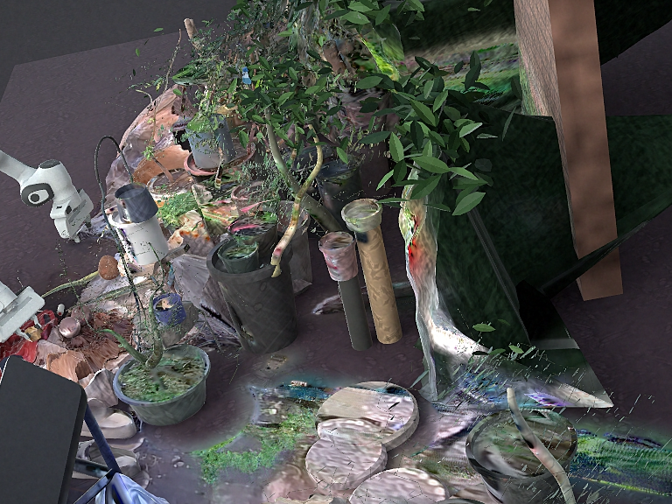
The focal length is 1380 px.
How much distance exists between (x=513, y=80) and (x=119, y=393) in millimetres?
1502

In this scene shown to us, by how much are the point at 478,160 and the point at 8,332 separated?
5.516 ft

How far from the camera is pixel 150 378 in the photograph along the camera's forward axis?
13.699 ft

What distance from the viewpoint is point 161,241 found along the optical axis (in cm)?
417.9

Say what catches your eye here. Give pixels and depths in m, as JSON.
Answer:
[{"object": "wide grey pot", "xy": [154, 383], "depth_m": 4.149}]

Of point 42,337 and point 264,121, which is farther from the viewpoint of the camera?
point 42,337

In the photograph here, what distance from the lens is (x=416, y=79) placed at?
4081mm

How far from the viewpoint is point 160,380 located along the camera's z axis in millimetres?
4159

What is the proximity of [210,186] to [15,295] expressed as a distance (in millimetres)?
767

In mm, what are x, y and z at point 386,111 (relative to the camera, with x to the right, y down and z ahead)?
(147, -410, 4034)

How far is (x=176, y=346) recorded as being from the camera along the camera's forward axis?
425.4 centimetres

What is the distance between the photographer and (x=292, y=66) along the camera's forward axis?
4.174 meters

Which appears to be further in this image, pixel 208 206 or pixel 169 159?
pixel 169 159

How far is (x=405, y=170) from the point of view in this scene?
3.742 m

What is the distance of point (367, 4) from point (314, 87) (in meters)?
0.679

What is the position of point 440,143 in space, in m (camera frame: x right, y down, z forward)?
(0.277, -0.286, 3.670)

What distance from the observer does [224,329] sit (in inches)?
175.62

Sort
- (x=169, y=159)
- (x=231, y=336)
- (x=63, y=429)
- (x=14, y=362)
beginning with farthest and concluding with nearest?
(x=169, y=159) > (x=231, y=336) > (x=14, y=362) > (x=63, y=429)
